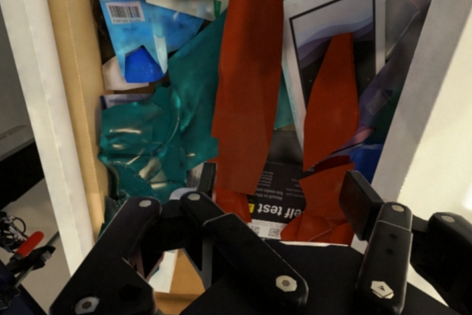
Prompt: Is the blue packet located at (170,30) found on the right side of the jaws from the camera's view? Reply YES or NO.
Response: NO

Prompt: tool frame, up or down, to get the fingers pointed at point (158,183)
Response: down

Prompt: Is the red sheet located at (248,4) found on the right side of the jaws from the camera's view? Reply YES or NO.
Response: NO

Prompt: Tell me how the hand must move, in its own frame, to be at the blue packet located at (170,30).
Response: 9.0 centimetres left, 7.5 centimetres up and 17.8 centimetres forward

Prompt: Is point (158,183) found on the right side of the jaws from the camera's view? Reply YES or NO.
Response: NO

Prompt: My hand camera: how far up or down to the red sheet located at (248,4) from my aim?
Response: 9.3 centimetres up

